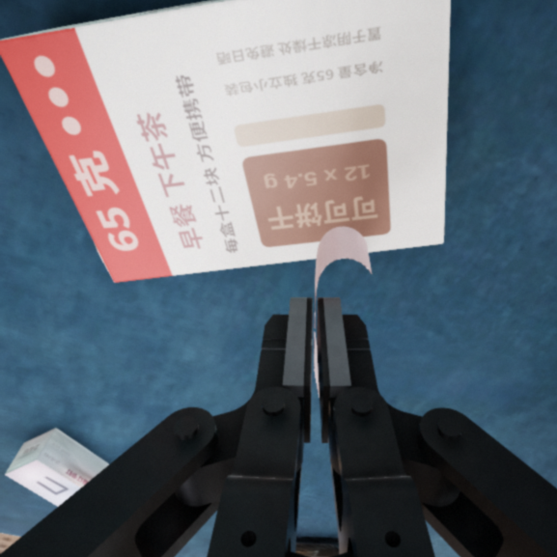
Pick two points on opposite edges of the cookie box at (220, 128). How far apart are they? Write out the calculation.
True size ~ 14.7 cm
Endpoints: (47, 149), (447, 101)
Size in the image = sqrt((447 - 47)**2 + (149 - 101)**2) = 403 px
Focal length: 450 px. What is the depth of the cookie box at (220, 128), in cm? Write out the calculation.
Distance from the camera = focal length * true size / size in the image = 450 * 14.7 / 403 = 16.4 cm
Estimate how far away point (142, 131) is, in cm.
16.3
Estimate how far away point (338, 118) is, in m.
0.159
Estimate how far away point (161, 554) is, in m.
0.093
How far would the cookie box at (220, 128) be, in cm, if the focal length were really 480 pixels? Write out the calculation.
Distance from the camera = focal length * true size / size in the image = 480 * 14.7 / 403 = 17.5 cm
